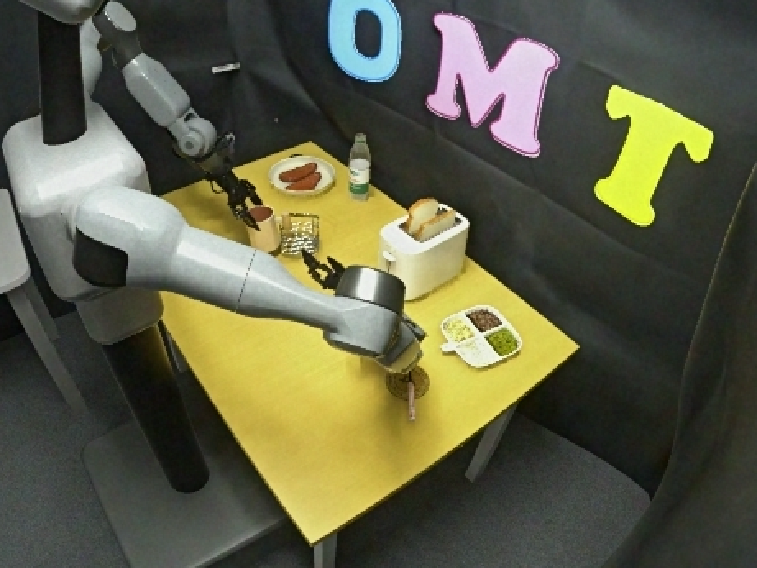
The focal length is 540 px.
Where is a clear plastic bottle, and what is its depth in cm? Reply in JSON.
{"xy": [360, 158], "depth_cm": 156.4}
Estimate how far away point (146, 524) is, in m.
1.402
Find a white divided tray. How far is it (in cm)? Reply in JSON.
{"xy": [449, 348], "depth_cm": 120.9}
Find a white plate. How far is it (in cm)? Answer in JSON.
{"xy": [301, 160], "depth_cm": 183.0}
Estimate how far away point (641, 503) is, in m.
1.577
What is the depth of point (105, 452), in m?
1.580
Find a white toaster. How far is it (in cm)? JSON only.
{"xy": [403, 260], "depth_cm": 126.4}
